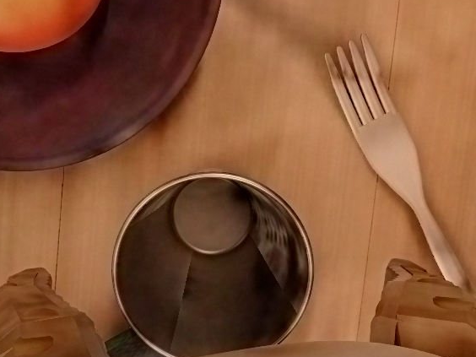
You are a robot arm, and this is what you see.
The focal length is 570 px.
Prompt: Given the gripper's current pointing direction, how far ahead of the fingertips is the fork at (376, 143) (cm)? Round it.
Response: 9 centimetres

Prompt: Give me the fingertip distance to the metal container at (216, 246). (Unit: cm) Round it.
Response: 9 centimetres

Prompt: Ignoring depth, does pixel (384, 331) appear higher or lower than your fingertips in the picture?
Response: lower

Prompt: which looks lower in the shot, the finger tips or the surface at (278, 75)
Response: the finger tips

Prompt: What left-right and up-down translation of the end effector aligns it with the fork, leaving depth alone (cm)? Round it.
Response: 8 centimetres right and 3 centimetres up

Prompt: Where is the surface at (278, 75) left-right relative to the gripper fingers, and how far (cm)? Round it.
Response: 3 centimetres right

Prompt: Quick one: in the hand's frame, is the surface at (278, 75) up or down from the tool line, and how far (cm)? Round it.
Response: 7 centimetres up

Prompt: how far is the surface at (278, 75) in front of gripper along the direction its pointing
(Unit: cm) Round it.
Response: 9 centimetres

